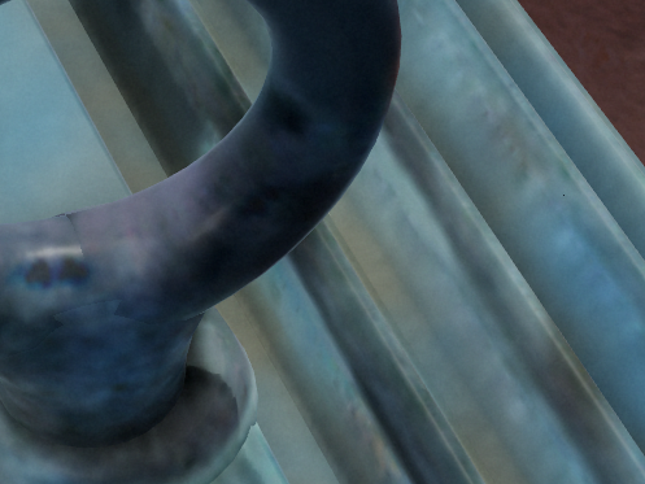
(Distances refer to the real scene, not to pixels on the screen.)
Between pixel (87, 4) and pixel (36, 270), how far is it?

73 mm

Is it pixel (148, 205) or pixel (87, 4) that's farther from the camera?

pixel (87, 4)

What's the distance to pixel (457, 469) from the camera position?

159 mm

